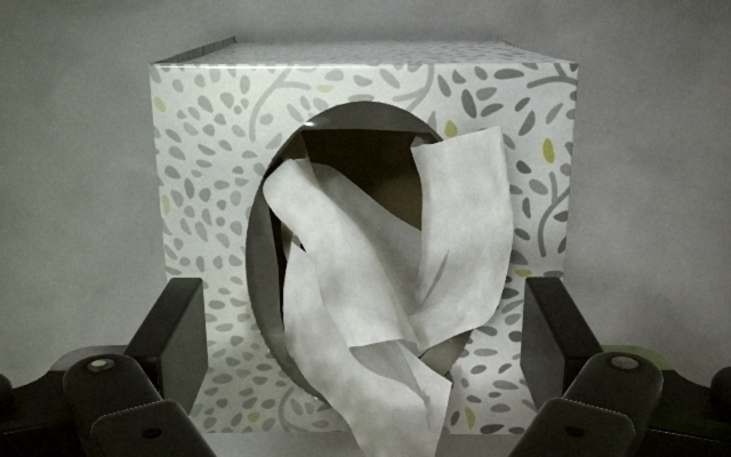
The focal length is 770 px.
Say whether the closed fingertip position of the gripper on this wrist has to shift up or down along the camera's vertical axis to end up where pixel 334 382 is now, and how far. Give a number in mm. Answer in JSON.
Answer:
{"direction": "down", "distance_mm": 22}

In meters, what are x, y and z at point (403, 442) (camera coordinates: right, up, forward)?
(0.009, -0.052, 0.188)

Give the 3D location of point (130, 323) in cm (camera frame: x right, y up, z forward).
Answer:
(-11.1, -4.5, 36.3)

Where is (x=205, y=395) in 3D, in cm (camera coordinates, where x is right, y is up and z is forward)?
(-4.8, -5.0, 22.9)

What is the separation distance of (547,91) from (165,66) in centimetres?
10.0

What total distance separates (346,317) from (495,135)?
0.064 metres

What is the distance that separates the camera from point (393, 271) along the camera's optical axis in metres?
0.231

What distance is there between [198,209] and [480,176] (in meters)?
0.077

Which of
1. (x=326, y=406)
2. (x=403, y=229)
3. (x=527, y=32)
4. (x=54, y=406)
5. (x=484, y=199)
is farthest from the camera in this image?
(x=527, y=32)

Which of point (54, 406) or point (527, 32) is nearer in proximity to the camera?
point (54, 406)

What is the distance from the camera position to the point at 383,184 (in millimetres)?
342

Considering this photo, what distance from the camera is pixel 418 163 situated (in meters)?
0.220

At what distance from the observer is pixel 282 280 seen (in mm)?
341

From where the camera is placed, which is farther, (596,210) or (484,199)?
(596,210)

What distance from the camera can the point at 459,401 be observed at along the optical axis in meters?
0.228

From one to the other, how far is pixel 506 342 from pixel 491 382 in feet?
0.045

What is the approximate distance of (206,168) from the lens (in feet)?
0.680

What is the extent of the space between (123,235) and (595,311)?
0.221 m

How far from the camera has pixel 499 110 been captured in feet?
0.667

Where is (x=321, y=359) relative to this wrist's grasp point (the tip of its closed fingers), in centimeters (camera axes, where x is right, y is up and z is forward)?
(-1.2, -1.7, 3.8)

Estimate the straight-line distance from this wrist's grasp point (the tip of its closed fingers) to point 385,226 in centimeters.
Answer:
9.4

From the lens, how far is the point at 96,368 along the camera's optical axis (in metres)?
0.121

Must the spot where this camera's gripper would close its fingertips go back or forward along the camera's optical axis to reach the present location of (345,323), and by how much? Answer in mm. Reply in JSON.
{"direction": "back", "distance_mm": 23}

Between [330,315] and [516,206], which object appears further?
[516,206]

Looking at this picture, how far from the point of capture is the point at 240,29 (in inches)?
12.72

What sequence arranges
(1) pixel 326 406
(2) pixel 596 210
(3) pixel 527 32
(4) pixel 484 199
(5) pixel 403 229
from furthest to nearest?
(2) pixel 596 210, (3) pixel 527 32, (5) pixel 403 229, (1) pixel 326 406, (4) pixel 484 199

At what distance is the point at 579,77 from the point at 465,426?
0.170m
